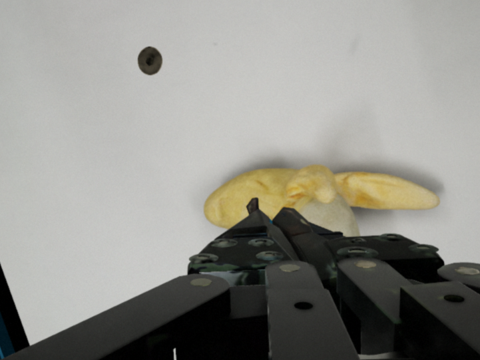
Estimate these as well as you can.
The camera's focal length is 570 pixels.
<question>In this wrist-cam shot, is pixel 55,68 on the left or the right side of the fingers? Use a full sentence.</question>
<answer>The side of the gripper that pixel 55,68 is on is the left.</answer>
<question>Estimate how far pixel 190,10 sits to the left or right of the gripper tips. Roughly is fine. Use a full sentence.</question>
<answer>Laterally, pixel 190,10 lies away from the gripper tips by 1 inch left.</answer>
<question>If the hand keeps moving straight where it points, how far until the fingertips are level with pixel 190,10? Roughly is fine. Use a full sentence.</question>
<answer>Projected onto the approach axis, the distance from the fingertips to pixel 190,10 comes to 8 inches.</answer>
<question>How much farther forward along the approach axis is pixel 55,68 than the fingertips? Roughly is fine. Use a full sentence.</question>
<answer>The fingertips would draw even with pixel 55,68 after a forward move of 10 inches.</answer>
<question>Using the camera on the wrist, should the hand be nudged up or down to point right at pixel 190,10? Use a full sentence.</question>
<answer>For pointing at pixel 190,10, the required shift in the wrist image is up.</answer>
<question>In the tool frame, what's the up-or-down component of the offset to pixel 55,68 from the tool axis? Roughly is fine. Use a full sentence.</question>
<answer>In the tool frame, the up-or-down offset from the tool line to pixel 55,68 is 2 inches up.</answer>
